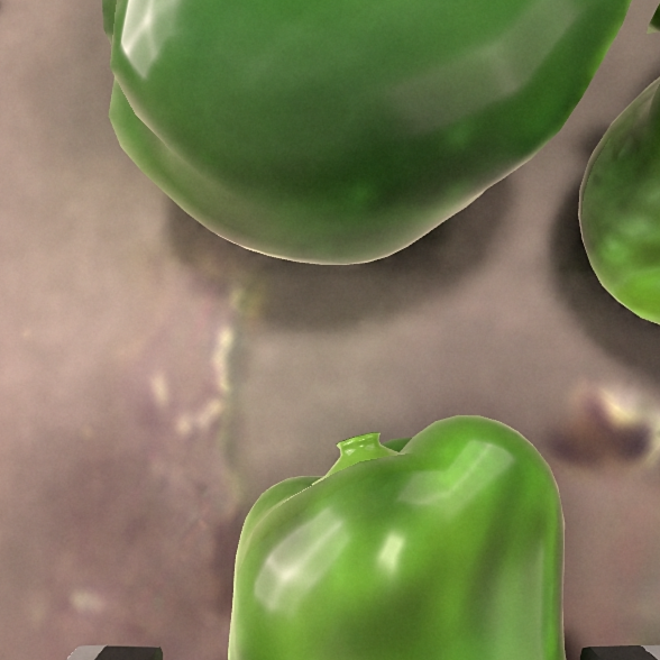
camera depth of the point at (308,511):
0.09 meters.
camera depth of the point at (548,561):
0.09 meters.
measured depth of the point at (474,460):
0.09 meters.
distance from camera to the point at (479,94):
0.08 meters.
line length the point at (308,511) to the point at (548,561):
0.05 meters.
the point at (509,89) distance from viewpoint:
0.08 meters.
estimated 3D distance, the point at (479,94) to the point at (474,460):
0.06 meters.
